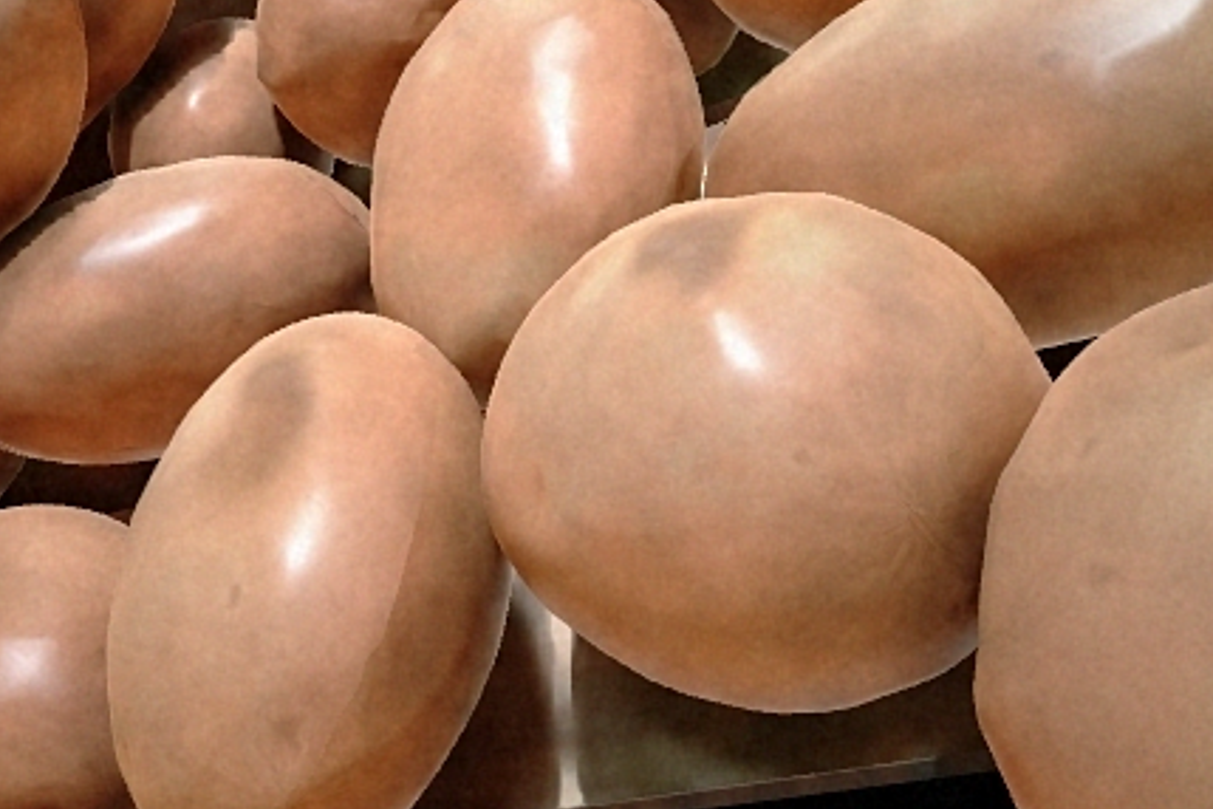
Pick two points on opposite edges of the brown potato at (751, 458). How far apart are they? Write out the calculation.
Physical span: about 4.5 cm
Endpoints: (684, 692), (828, 195)
Span in pixels = sqrt((828 - 684)^2 + (692 - 195)^2) = 517 px
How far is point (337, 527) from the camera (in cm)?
11.5
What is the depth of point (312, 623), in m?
0.11
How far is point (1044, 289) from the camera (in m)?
0.13
